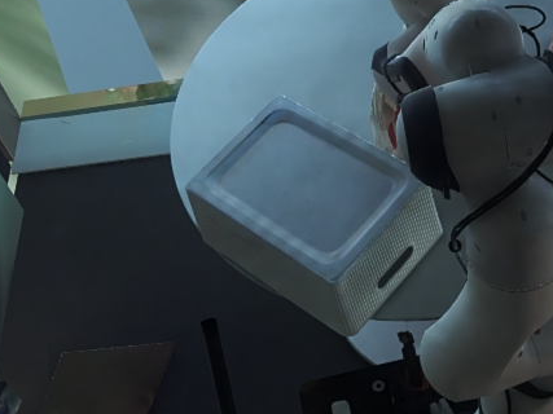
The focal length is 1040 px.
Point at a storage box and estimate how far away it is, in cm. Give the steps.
Location: (292, 189)
Edge pixels: (224, 147), (409, 273)
Apparent size = √((409 − 224)² + (273 − 147)²) = 224 px
True size ≈ 40.0 cm
Depth = focal length × true size / apparent size = 1040 × 40.0 / 224 = 185.7 cm
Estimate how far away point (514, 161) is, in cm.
108.1
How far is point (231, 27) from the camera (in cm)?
233.6
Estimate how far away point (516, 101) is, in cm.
106.9
